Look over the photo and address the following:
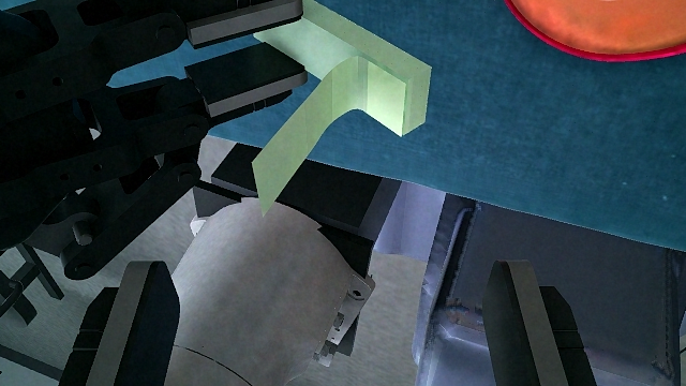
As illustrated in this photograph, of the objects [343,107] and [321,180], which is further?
[321,180]

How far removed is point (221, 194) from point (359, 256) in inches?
5.26

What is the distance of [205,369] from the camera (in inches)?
15.34

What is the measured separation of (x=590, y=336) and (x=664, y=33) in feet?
0.915

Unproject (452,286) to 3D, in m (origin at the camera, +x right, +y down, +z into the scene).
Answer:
(0.098, 0.084, 0.494)

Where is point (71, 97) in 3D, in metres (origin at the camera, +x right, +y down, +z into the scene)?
(-0.071, -0.025, 0.145)

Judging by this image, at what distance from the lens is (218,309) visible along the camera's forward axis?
42.0 cm

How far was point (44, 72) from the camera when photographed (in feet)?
0.451

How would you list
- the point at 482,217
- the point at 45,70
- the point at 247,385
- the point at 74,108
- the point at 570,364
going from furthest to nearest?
the point at 482,217
the point at 247,385
the point at 74,108
the point at 45,70
the point at 570,364

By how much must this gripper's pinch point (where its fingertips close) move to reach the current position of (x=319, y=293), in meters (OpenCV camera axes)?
(-0.016, 0.064, 0.334)

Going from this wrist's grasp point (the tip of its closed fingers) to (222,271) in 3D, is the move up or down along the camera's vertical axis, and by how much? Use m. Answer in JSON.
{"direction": "down", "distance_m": 0.044}

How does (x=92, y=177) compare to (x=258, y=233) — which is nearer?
(x=92, y=177)

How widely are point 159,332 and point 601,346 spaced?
1.388 ft

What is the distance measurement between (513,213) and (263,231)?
0.251 meters

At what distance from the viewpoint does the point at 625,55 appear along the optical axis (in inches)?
10.73

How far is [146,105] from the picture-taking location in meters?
0.186

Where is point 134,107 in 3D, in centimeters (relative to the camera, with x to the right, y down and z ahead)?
(-6.9, -2.8, 18.4)

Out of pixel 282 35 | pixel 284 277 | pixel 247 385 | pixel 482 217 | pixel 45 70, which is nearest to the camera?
pixel 45 70

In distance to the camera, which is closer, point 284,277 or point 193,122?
point 193,122

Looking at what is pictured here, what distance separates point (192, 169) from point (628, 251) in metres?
0.459

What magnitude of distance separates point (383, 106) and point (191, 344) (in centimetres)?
30.0

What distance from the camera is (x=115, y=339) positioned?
106mm

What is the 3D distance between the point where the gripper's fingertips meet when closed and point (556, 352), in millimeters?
51

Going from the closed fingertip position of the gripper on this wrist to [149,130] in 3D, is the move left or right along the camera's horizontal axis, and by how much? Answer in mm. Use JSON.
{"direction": "left", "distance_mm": 56}

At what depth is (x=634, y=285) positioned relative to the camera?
0.488m

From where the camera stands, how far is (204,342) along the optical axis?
40.2 cm

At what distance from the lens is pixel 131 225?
0.622 ft
